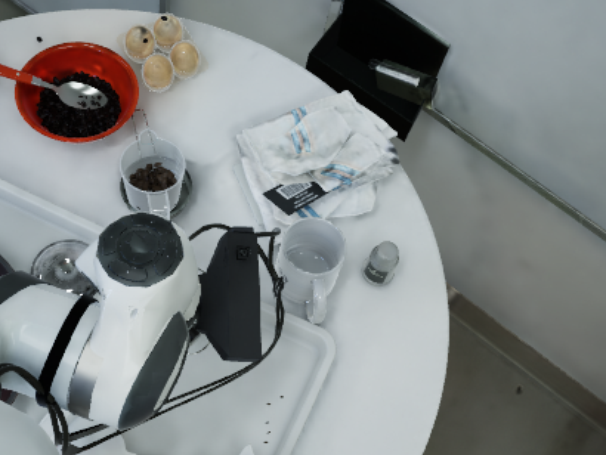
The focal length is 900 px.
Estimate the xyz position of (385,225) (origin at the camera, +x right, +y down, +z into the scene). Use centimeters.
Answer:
(11.4, -0.3, 125.6)

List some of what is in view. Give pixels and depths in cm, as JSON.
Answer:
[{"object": "white mug", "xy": [308, 275], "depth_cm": 110.2}, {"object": "white folded cloths", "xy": [309, 148], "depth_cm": 123.2}, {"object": "clear cup", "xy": [164, 200], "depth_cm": 114.0}, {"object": "red bowl", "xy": [61, 65], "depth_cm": 126.9}]

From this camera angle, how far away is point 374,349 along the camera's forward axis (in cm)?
116.9

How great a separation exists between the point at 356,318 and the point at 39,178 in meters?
0.467

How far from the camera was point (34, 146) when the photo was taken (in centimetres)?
123.8

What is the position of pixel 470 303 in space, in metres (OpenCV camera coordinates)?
(0.361, 0.164, 1.945)

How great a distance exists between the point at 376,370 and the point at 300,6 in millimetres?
753

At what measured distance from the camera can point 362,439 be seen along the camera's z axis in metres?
1.113

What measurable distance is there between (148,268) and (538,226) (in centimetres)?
105.7

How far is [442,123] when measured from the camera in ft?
5.155

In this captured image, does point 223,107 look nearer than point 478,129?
Yes

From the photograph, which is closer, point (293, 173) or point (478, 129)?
point (293, 173)

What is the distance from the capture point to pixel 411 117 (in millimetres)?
1531

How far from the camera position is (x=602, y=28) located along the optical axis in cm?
123.0

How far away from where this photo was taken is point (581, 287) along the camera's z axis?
1.670 m

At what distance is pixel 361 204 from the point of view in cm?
123.1

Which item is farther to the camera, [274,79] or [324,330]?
[274,79]

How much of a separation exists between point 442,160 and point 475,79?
0.248 meters
